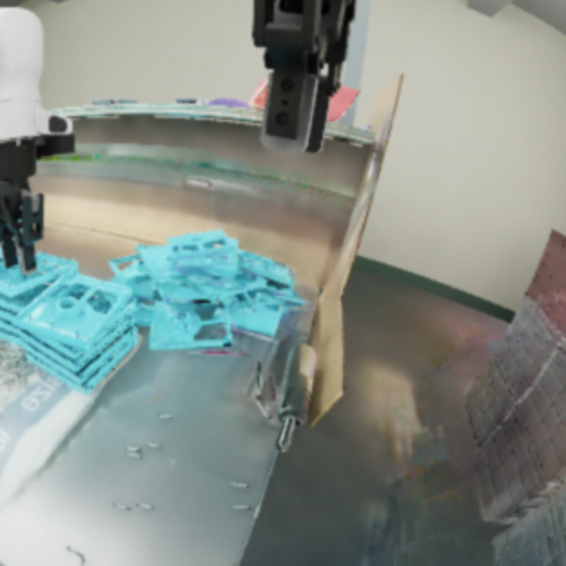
The distance separating the point at (131, 470) and the flat beige sheet at (44, 427) is roughly 10.3 centimeters.
From the camera's viewpoint, the farther of the flat beige sheet at (44, 427) and the tan cardboard sheet at (325, 398) is the tan cardboard sheet.
The range from the camera to the point at (135, 548) is 18.3 centimeters.
